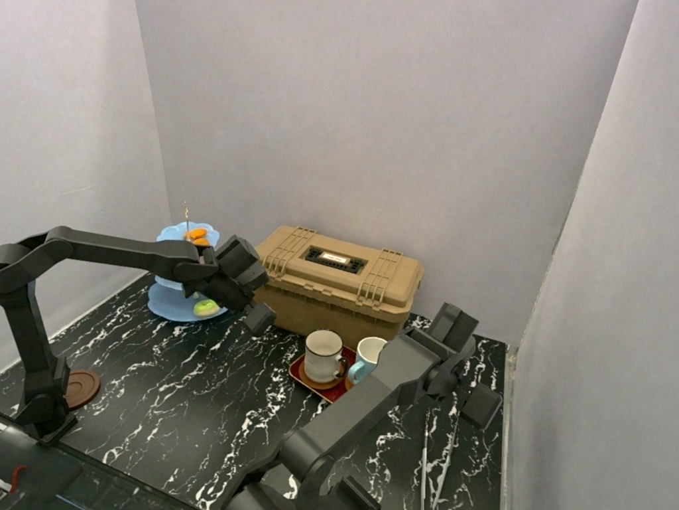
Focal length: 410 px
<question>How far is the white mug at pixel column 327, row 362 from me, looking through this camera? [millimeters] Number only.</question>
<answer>921</answer>
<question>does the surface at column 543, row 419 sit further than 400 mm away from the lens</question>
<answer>Yes</answer>
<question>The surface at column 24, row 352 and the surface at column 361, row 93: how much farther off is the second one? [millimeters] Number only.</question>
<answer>318</answer>
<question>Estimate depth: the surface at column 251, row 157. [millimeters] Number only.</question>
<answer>1194</answer>
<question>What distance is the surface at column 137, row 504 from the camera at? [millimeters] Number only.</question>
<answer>721</answer>
